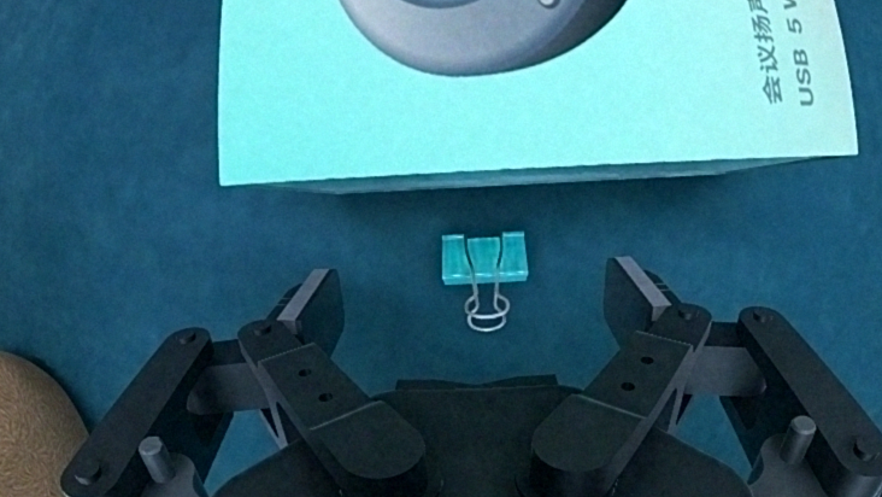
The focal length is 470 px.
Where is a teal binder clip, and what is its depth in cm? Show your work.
Position in the image: (498, 255)
Opposite edges: (444, 283), (526, 279)
Size in pixels = √((526 − 444)² + (283 − 279)²) = 82 px
Physical size ≈ 3.1 cm
Distance = focal length × physical size ÷ size in pixels = 470 × 3.1 ÷ 82 = 17.8 cm
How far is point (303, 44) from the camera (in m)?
0.103
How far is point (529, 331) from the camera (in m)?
0.182
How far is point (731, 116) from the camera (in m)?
0.094
